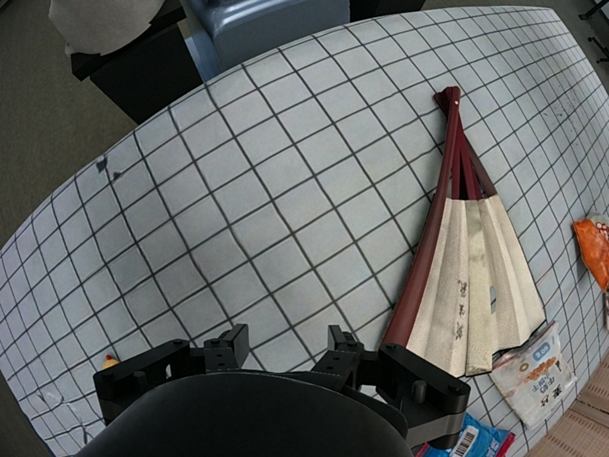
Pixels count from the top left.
Is the folding paper fan @ column 473, row 257 more than 6.3 inches from where the picture was taken? -> Yes
Depth reading at the white snack bag @ column 527, row 382? Report lengths in inches. -> 9.5 inches
As seen in the photo, which lies farther from the camera: point column 156, row 256 or point column 390, row 347? -> Point column 156, row 256
What depth does the camera see point column 600, row 150 at? Report lengths in inches. -> 12.5 inches
Estimate depth: point column 340, row 157. Report lengths in inches. -> 10.8 inches
